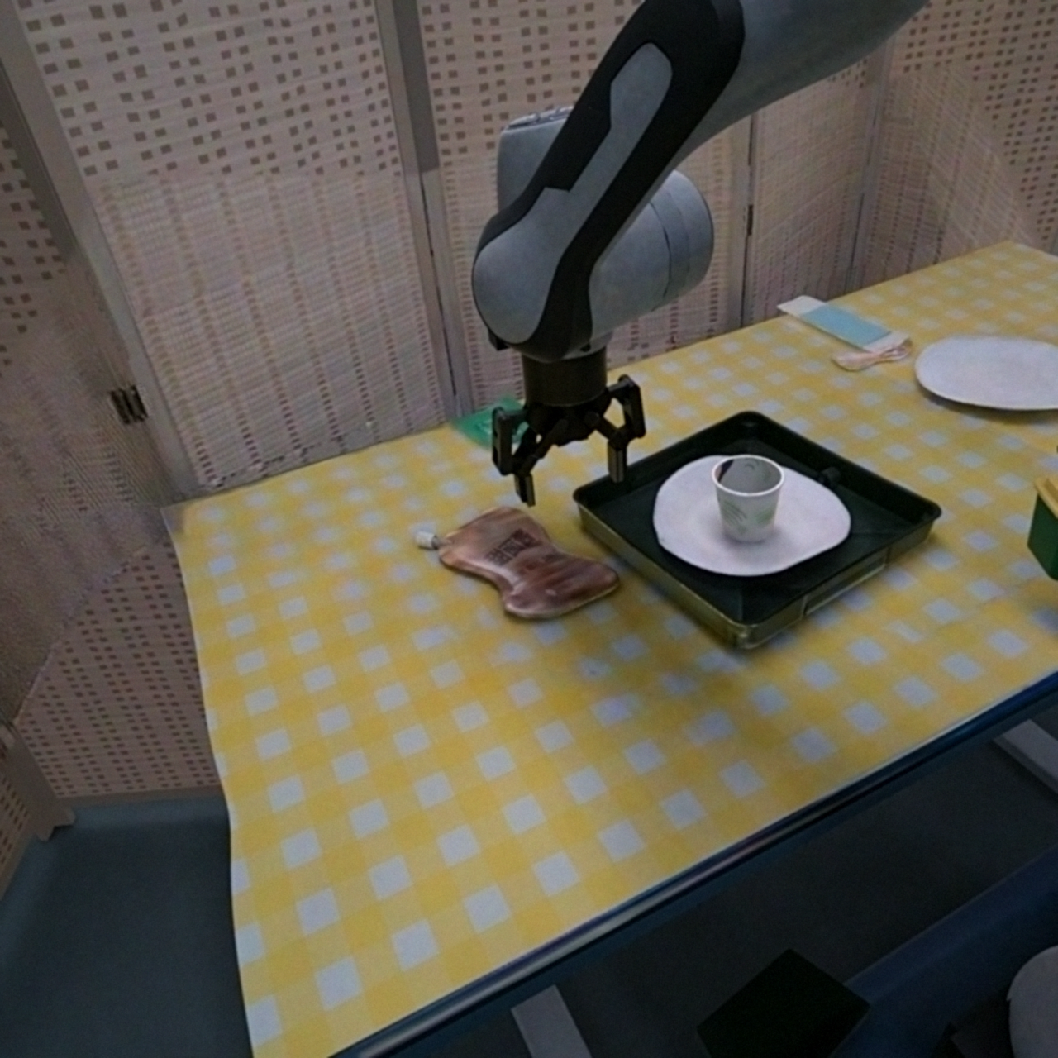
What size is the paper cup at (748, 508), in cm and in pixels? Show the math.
Actual size: about 8.9 cm
Endpoints: (748, 455), (748, 541)
Size in pixels = 541 - 455 = 86 px
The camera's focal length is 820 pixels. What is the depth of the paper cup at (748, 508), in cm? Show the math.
Distance from the camera = focal length * actual size / size in pixels = 820 * 8.9 / 86 = 84.9 cm
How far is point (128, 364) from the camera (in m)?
0.964
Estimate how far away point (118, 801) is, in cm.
148.8
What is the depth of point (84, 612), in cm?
121.6
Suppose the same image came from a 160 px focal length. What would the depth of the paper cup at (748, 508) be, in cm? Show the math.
Distance from the camera = focal length * actual size / size in pixels = 160 * 8.9 / 86 = 16.6 cm
